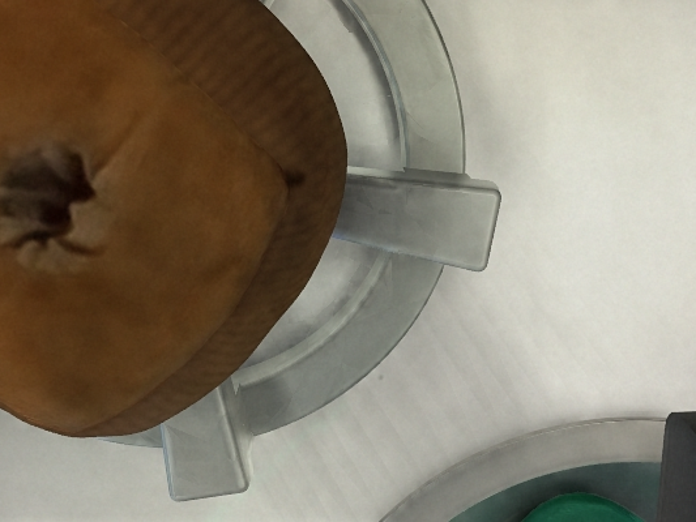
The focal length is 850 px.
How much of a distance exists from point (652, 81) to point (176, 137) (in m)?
0.119

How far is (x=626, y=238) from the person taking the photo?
0.197 m

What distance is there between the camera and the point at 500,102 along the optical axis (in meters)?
0.189

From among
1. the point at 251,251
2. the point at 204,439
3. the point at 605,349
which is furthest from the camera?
the point at 605,349

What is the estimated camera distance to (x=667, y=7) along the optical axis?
18.4cm

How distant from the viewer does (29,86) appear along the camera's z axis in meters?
0.112

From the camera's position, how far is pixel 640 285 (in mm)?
199

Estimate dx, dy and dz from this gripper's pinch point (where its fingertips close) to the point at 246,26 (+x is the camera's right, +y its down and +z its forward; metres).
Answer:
(-0.010, -0.059, 0.006)

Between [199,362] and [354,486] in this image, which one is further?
[354,486]

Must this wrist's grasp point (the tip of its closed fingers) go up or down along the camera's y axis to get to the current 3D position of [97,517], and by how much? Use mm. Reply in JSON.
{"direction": "down", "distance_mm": 40}

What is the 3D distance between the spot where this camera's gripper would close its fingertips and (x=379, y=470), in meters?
0.096

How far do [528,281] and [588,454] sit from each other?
0.046 meters

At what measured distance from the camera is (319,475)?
0.692 feet

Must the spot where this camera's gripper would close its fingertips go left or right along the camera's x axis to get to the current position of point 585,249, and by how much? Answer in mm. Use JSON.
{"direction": "right", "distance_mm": 60}

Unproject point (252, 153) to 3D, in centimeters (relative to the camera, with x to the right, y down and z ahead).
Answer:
(-1.3, -1.5, 11.9)

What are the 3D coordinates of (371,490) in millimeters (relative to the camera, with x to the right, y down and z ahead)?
(6, 57, 212)

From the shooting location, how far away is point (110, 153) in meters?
0.115

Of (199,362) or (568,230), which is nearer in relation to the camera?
(199,362)

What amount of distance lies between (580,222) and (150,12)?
0.382 feet

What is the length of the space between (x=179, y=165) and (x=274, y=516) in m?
0.124

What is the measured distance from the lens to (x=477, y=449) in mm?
209

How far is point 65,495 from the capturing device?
212 mm

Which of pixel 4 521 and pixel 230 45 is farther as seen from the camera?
pixel 4 521

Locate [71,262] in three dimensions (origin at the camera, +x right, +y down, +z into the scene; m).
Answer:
(-0.038, 0.000, 0.117)

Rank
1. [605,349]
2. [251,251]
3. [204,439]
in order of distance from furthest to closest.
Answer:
[605,349] > [204,439] > [251,251]

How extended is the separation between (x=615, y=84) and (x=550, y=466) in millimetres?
93
